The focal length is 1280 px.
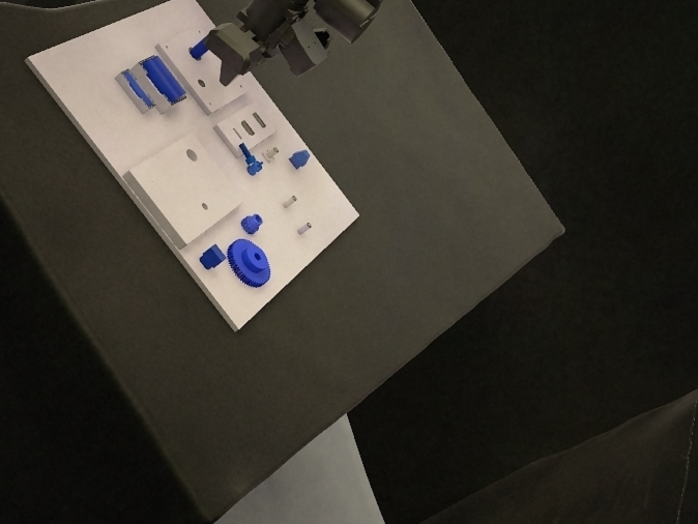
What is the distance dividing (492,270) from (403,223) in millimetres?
200

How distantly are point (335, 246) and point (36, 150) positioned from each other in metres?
0.48

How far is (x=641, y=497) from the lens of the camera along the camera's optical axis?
1.97m

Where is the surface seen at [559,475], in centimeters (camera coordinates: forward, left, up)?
(227.6, -37.5, -38.0)

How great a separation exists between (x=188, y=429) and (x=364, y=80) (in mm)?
863

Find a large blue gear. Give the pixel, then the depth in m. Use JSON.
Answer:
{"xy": [254, 270], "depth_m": 1.504}

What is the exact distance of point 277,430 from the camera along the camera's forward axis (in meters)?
1.41

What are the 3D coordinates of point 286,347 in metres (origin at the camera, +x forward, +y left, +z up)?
(1.510, 0.074, -0.101)

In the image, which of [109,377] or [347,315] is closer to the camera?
[109,377]

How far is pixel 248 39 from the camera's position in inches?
59.29

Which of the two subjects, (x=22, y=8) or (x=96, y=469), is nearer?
(x=96, y=469)

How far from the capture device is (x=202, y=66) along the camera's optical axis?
165.7cm

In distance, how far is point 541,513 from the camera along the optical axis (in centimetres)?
218.3

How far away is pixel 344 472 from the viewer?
2.73 meters

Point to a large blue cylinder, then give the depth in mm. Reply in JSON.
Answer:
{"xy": [158, 74], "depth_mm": 1539}

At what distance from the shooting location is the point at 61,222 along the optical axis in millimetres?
1332

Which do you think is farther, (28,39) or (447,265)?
(447,265)

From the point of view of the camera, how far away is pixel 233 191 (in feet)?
5.11

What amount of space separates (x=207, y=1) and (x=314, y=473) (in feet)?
3.89
